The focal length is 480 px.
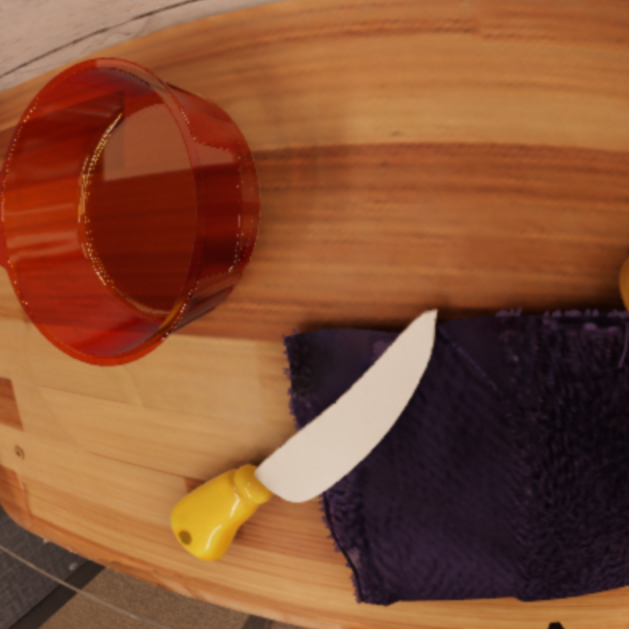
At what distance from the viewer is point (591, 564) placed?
118mm

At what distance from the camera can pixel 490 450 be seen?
128 millimetres

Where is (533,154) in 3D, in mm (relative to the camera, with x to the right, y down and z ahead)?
(57, -43, 112)

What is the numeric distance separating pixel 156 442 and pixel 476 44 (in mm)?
179

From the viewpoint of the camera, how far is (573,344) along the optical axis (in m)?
0.11

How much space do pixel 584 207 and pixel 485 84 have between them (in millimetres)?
43

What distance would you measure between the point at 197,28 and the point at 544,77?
109 mm

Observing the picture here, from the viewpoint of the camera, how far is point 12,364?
0.20 m

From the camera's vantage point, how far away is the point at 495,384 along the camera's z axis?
124mm

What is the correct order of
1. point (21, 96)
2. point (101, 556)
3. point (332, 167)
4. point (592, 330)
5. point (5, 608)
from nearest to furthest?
point (592, 330)
point (332, 167)
point (21, 96)
point (101, 556)
point (5, 608)

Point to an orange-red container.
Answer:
(120,146)

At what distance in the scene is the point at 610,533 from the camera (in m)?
0.11

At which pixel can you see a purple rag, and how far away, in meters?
(520,492), 0.123 meters

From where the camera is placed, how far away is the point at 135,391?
0.582ft

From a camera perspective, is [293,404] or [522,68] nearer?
[522,68]

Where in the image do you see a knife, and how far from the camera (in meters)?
[344, 444], 0.141 meters

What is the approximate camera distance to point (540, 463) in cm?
11.9

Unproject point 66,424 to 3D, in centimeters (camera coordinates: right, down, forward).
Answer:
(-11.7, 5.0, 20.0)

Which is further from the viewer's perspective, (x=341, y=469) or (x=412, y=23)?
(x=341, y=469)

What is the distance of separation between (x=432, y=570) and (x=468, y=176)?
127mm
